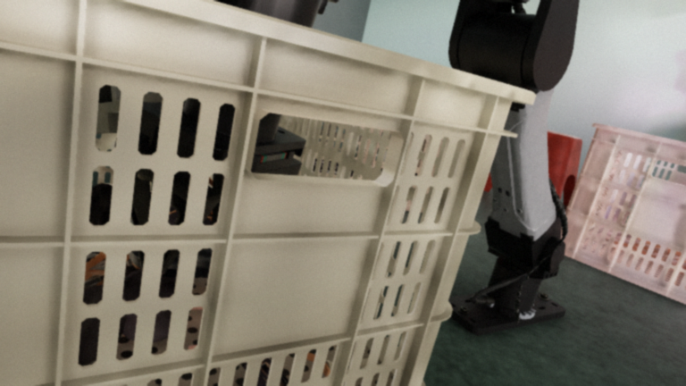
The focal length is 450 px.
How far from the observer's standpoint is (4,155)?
0.171m

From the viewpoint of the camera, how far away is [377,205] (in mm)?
279

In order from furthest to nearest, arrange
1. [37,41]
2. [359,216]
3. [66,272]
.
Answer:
[359,216] > [66,272] > [37,41]

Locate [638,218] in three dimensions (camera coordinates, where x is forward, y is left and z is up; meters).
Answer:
(0.856, -0.565, -0.049)

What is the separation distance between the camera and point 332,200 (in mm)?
259

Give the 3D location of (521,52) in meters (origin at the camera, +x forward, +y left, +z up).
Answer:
(0.376, -0.150, 0.118)

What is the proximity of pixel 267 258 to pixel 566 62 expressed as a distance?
1.070 feet

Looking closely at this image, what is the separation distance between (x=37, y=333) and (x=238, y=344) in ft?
0.326

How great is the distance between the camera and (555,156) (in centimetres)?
130.3

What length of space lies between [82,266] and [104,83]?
82 millimetres

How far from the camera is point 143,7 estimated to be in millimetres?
177

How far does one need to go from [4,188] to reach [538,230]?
501 millimetres

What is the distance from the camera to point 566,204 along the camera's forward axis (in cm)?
148.9

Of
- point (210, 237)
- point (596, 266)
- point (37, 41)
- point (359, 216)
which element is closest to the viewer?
point (37, 41)

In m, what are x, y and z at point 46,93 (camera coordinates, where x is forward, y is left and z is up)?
(0.171, 0.113, 0.038)

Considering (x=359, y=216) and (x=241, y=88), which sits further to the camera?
(x=359, y=216)

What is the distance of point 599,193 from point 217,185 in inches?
32.64

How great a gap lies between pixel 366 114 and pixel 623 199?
4.325 ft

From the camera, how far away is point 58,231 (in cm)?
18.9

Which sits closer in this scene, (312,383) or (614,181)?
(312,383)

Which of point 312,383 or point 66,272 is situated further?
point 312,383

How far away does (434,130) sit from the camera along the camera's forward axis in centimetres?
28.4

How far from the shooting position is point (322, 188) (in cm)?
25.2
